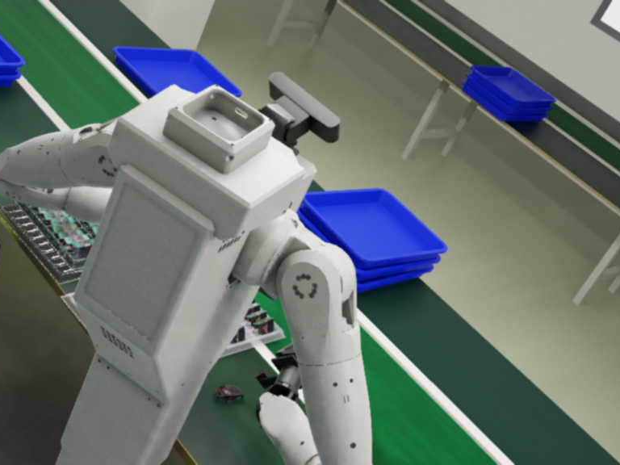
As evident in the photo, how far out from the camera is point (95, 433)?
1.909 metres

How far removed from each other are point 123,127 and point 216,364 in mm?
1077

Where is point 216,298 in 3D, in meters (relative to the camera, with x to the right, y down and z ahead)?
(-0.164, 0.116, 1.663)

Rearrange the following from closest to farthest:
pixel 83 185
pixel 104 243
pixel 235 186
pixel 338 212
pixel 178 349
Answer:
pixel 235 186 < pixel 104 243 < pixel 178 349 < pixel 83 185 < pixel 338 212

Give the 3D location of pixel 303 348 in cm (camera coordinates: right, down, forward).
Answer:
(-1.2, 20.0, 163.4)

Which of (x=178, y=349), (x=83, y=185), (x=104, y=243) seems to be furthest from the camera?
(x=83, y=185)

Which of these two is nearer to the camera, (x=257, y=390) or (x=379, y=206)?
(x=257, y=390)

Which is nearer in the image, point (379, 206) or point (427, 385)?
point (427, 385)

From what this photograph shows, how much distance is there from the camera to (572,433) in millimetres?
2833

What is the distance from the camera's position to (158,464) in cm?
201.6

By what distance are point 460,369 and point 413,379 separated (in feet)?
0.689

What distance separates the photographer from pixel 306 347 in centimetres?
163.1

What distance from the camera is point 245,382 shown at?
2.396 m

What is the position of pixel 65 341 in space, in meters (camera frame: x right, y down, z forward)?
(-0.864, 0.384, 3.323)

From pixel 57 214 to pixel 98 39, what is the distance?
4.769 feet

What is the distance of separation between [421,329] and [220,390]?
85.0 cm

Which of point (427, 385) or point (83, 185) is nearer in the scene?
point (83, 185)

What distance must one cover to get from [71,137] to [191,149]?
446mm

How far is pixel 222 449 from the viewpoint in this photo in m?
2.169

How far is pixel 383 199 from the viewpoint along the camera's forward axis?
3.335 meters

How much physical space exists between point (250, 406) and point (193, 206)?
3.302 feet

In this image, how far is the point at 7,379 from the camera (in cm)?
305.8

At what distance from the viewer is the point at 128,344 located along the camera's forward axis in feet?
5.211
